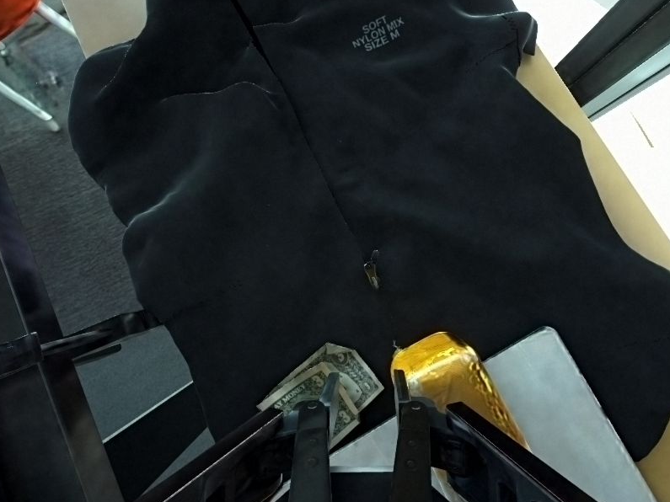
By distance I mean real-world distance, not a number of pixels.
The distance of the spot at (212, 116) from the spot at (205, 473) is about 26.7 cm.
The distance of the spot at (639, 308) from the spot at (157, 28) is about 50.7 cm.
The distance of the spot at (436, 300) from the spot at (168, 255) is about 24.3 cm.
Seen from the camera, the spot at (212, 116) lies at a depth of 26.1 cm.
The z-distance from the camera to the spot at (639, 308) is 19.3 cm.
